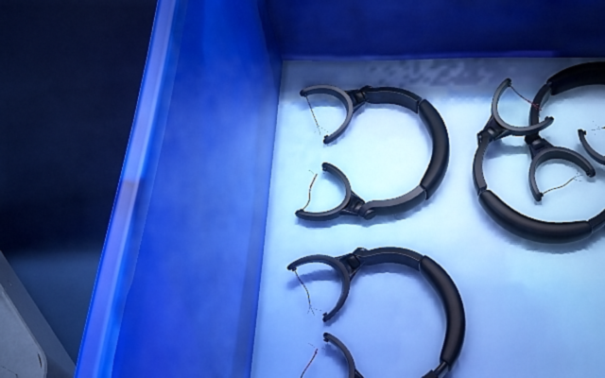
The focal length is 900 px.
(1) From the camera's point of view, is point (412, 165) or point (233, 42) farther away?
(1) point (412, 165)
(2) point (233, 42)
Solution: 1
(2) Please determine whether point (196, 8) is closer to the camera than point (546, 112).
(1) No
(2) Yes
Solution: 2
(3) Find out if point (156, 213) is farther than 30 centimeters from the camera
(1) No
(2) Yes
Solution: 2
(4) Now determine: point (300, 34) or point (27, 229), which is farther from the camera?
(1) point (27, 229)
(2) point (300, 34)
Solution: 1
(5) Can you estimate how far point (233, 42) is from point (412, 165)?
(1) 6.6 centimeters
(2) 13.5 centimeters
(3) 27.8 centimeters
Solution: 3
